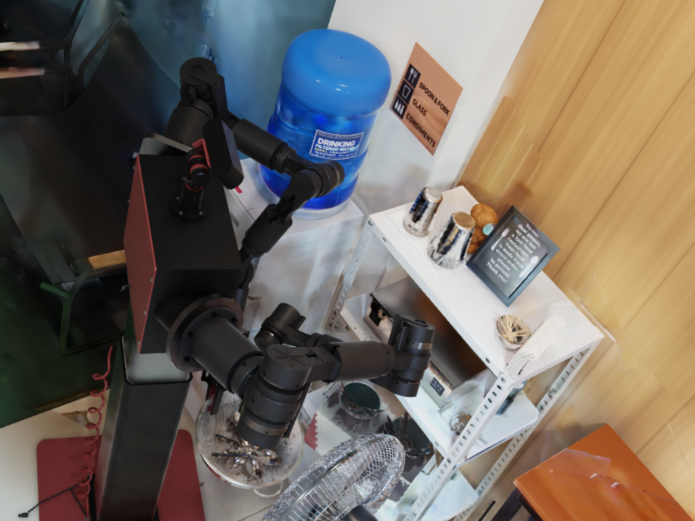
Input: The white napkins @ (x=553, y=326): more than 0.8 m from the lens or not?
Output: Yep.
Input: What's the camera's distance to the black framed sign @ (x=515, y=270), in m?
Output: About 1.93 m.
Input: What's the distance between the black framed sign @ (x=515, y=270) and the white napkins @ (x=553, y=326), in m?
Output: About 0.17 m.
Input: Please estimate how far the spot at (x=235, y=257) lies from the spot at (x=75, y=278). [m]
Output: About 1.28 m.
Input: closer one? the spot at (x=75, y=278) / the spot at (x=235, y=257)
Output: The spot at (x=235, y=257).
